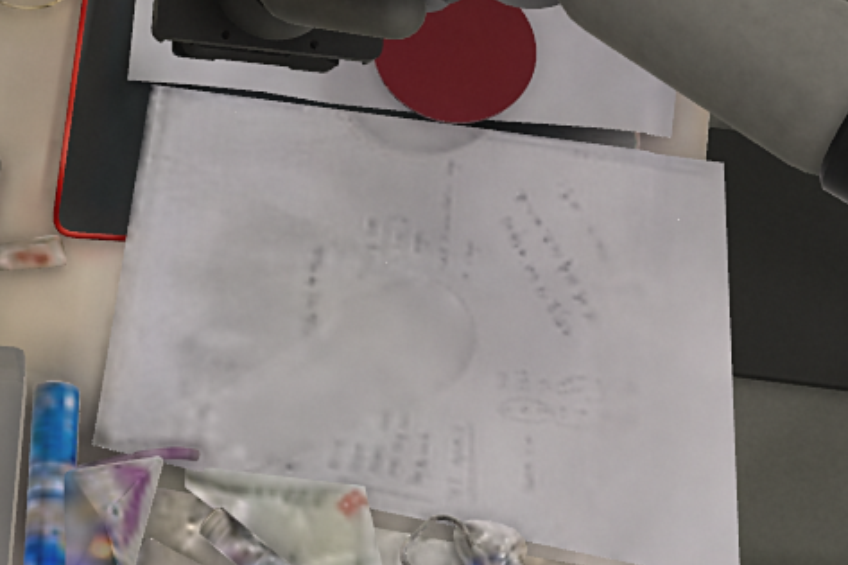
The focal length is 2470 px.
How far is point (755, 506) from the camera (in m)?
1.794
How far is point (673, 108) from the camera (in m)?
1.306
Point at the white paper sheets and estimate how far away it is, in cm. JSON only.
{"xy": [499, 343], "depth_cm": 126.2}
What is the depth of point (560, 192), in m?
1.289
